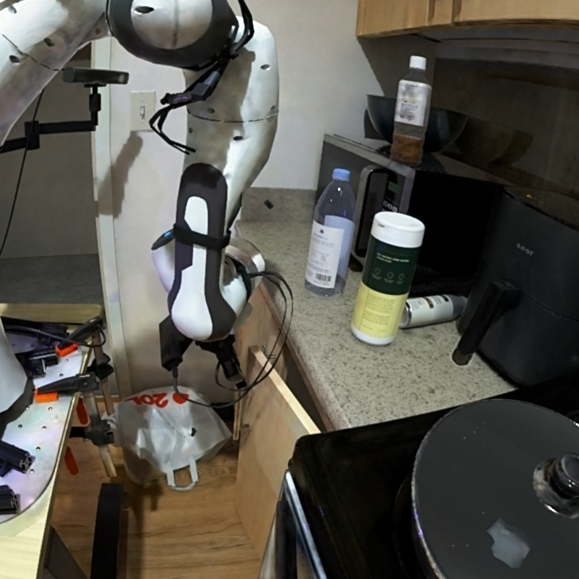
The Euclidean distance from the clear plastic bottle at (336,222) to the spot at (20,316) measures 67 cm.
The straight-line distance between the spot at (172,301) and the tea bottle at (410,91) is 57 cm.
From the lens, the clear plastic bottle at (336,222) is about 72 cm away.
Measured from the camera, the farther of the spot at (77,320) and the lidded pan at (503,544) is the spot at (77,320).
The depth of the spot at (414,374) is 62 cm.
